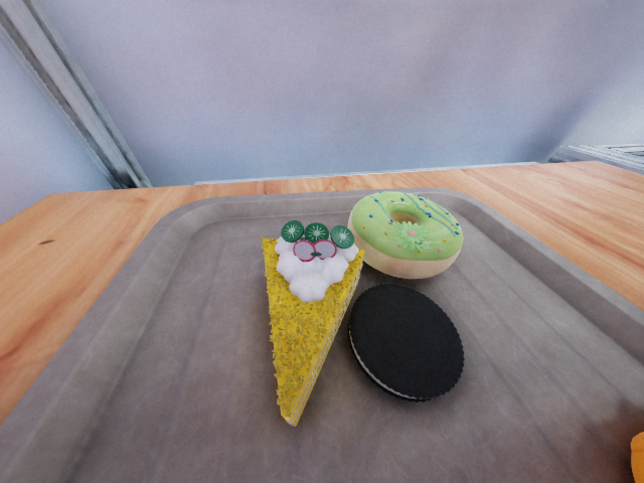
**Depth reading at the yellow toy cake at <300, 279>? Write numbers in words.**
Three inches

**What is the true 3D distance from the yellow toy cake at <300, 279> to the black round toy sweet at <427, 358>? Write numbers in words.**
Two inches

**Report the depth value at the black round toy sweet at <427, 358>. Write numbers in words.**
Three inches

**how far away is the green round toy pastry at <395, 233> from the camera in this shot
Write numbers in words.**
Four inches

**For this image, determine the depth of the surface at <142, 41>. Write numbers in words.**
Seven inches

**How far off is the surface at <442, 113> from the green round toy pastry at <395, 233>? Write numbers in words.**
Twelve inches

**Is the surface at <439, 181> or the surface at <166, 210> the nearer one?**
The surface at <166, 210>

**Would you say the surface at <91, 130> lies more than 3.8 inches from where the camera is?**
Yes

